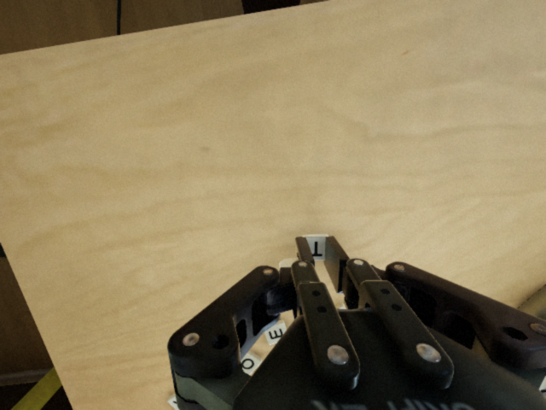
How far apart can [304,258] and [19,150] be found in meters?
0.22

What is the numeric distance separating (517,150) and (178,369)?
24.9 cm

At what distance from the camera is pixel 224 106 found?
166 mm

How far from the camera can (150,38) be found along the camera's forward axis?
15.6 centimetres

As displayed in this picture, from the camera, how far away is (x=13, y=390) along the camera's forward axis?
1060 mm

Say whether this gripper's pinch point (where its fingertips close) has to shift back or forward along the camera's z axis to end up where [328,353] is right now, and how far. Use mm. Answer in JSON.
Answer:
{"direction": "back", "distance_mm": 102}

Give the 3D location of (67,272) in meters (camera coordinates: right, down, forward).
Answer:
(-0.168, 0.055, 0.194)

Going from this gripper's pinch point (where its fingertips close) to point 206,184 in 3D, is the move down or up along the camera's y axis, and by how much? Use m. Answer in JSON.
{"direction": "up", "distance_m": 0.046}

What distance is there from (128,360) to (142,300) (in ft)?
0.21

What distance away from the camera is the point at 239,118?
0.17 m

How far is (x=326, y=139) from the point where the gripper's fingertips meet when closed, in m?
0.08

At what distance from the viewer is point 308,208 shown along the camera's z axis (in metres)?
0.18

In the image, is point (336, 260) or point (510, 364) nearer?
point (510, 364)

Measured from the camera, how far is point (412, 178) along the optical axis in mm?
178

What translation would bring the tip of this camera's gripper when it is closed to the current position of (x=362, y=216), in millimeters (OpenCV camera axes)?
(40, -22, 16)

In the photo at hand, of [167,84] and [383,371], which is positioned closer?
[383,371]

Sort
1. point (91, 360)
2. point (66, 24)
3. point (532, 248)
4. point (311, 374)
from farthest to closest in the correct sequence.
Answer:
point (66, 24) → point (91, 360) → point (532, 248) → point (311, 374)

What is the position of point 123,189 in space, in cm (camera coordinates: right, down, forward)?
(-11.3, -1.2, 17.9)

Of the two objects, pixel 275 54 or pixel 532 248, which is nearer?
pixel 275 54

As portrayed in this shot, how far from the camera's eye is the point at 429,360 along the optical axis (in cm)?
6.4

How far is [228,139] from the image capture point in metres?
0.17

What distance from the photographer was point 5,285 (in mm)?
1019

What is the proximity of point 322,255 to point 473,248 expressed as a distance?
129mm

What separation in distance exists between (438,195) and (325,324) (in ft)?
0.52

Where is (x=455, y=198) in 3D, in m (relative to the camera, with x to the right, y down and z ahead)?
(0.140, -0.005, 0.182)

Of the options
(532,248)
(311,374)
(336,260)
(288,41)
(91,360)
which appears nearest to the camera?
(311,374)

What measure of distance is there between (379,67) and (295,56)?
0.188ft
